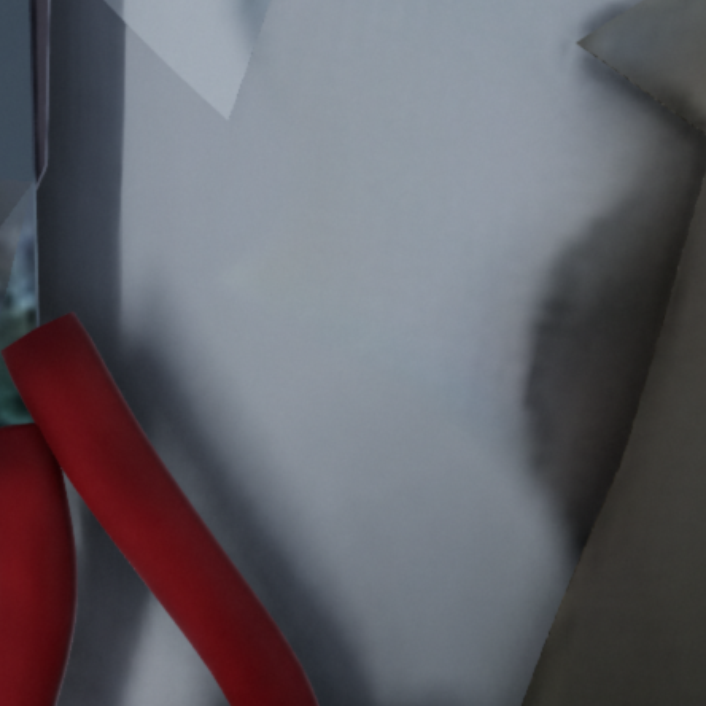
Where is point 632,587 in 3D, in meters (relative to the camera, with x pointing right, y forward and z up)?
(0.040, 0.160, -0.033)

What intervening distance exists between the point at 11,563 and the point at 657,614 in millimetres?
91

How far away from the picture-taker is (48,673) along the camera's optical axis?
0.146 m

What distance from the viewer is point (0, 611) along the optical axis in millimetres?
144

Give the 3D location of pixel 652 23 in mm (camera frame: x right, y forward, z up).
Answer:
(43, 156, 48)

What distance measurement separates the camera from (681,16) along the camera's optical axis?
6.09 inches

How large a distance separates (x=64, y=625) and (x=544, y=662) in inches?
2.74

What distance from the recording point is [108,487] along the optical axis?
142 millimetres

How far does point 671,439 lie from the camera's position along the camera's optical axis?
0.156 metres

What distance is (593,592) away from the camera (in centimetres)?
16.1

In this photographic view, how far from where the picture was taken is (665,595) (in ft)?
0.525

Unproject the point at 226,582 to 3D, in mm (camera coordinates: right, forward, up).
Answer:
(-17, 145, -30)

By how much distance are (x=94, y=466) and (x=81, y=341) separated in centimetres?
1.6

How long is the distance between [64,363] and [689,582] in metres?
0.093

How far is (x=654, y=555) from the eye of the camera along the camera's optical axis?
0.159m

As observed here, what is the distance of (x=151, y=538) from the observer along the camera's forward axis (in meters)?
0.143
